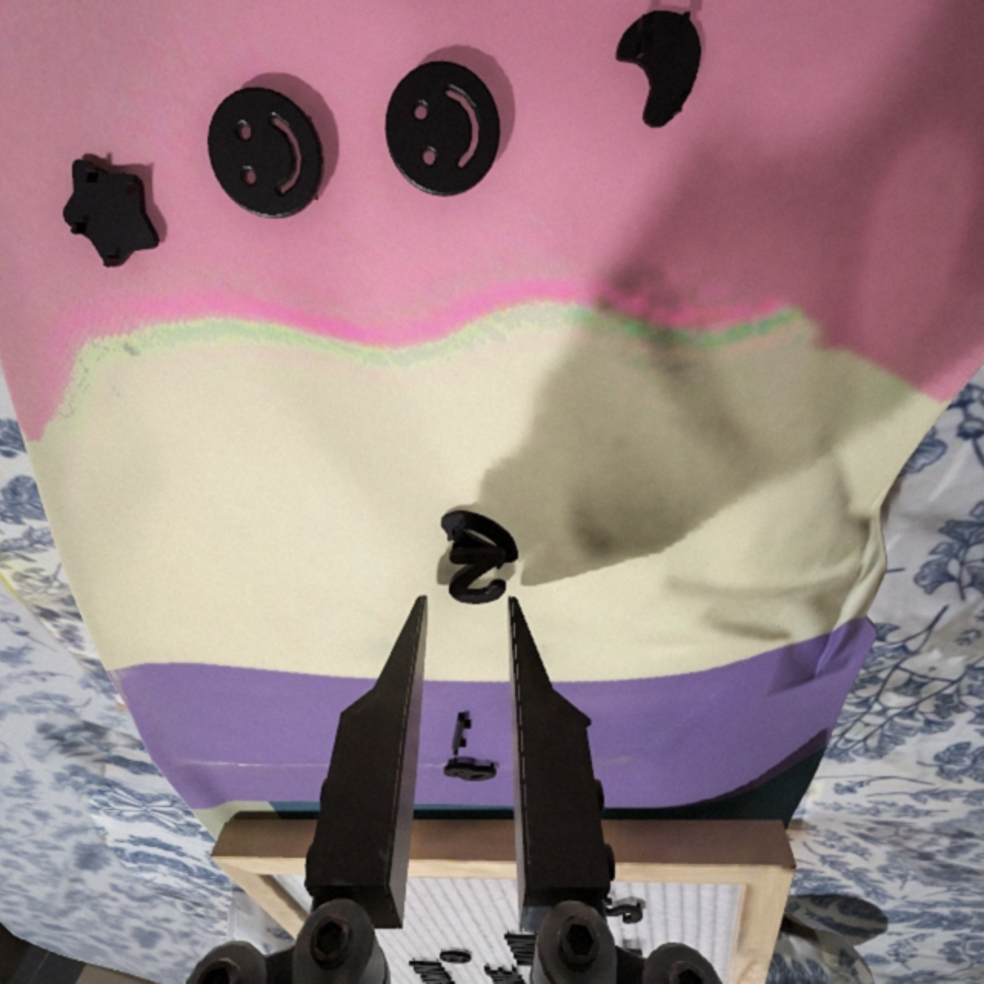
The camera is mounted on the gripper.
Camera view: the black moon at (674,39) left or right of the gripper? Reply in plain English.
The lateral correction needed for the black moon at (674,39) is to the right.
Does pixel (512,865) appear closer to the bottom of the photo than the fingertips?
Yes.
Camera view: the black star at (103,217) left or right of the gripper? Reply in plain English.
The lateral correction needed for the black star at (103,217) is to the left.
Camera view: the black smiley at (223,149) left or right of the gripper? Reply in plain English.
The lateral correction needed for the black smiley at (223,149) is to the left.
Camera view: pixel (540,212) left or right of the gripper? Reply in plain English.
The lateral correction needed for pixel (540,212) is to the right.
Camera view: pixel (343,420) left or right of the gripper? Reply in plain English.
The lateral correction needed for pixel (343,420) is to the left.
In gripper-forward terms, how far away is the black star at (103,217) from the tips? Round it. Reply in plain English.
Looking down the gripper's axis, the fingertips are behind the black star at (103,217) by 2 cm.
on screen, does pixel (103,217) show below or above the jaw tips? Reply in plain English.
In the image, pixel (103,217) is above the jaw tips.
